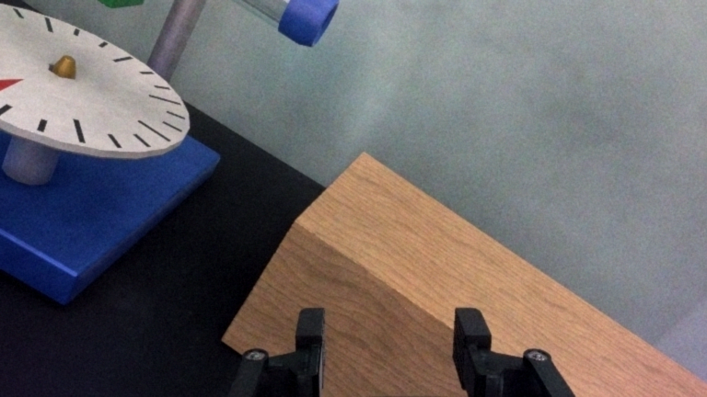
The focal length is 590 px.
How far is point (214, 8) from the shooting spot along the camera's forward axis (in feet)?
1.501

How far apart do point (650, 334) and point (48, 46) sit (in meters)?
0.500

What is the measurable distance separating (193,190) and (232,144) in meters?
0.101

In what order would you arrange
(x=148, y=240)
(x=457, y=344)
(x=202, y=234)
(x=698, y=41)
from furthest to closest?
1. (x=698, y=41)
2. (x=202, y=234)
3. (x=148, y=240)
4. (x=457, y=344)

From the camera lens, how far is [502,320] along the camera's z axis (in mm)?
275

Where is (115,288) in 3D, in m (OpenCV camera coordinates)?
(-0.109, 0.041, 0.269)

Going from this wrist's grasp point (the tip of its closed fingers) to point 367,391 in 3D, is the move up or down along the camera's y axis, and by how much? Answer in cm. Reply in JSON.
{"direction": "down", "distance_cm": 4.3}

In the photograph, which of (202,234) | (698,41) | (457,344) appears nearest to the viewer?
(457,344)

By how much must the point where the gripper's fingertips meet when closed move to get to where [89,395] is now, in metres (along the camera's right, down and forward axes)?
(-0.110, 0.029, 0.034)

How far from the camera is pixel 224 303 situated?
30.1 cm

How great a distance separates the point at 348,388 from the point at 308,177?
24.2cm

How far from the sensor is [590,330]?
32.4cm

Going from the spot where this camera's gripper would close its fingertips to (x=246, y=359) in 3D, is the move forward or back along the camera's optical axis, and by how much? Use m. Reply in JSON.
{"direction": "back", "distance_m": 0.028}

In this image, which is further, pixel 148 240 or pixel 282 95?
pixel 282 95

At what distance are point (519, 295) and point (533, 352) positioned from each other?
15.5 centimetres

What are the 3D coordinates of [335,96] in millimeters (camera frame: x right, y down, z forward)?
(-14, -81, 470)

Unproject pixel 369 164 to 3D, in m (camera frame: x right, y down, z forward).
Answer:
(0.010, -0.020, 0.350)

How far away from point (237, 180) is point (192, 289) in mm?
131

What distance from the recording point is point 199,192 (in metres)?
0.374

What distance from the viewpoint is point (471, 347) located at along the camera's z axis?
16.9 cm

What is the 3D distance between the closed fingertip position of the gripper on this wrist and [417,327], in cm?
6.5

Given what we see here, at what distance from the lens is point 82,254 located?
0.802 feet

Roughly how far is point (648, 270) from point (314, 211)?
34.9cm

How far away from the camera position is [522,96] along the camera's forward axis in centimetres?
44.9

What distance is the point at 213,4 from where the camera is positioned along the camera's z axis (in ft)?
1.497

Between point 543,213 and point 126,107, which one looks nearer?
point 126,107

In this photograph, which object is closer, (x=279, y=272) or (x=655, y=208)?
(x=279, y=272)
